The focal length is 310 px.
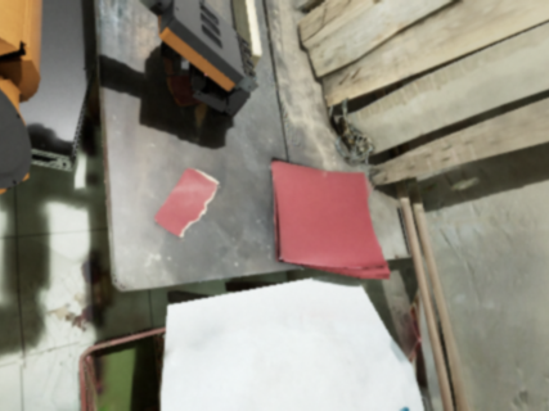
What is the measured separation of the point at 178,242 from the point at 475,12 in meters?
0.69

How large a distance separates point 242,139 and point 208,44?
250 mm

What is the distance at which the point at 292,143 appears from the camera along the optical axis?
27.41 inches

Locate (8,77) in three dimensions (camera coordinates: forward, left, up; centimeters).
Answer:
(25.1, 22.0, 10.6)

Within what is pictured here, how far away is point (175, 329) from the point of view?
0.56m

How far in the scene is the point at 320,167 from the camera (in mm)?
726

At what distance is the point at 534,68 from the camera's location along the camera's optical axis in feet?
1.82

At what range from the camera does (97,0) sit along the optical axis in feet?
1.75

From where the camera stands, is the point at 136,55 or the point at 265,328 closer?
the point at 136,55

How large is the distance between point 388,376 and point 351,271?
339 mm

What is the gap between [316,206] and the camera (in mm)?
686

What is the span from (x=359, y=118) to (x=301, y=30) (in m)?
0.27

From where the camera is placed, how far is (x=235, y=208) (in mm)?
591

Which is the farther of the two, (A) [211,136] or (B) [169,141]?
(A) [211,136]

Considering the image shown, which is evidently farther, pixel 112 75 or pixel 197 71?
pixel 112 75

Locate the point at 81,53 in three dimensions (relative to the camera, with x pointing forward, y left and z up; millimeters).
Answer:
(872, 553, 436)

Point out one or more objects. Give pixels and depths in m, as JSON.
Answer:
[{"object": "grey slat", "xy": [464, 91], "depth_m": 0.616}, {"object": "cracked plank", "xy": [309, 27], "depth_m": 0.744}, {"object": "pale plank", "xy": [369, 28], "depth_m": 0.678}, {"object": "sandpaper sheet", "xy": [307, 209], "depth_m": 0.671}, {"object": "brown pipes", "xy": [448, 332], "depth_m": 0.828}]

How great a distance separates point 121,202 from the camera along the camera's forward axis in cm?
48.9
